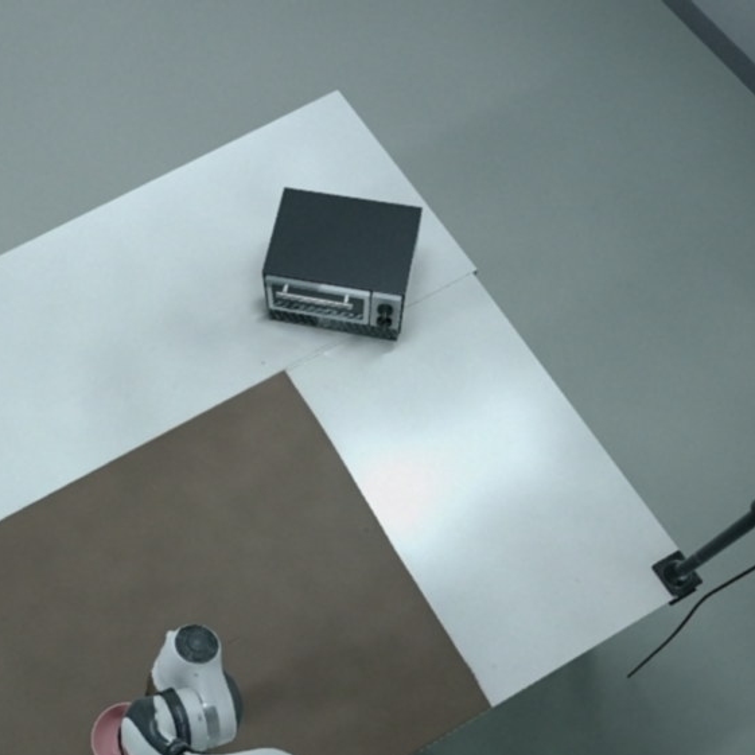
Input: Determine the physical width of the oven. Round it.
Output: About 0.3 meters.
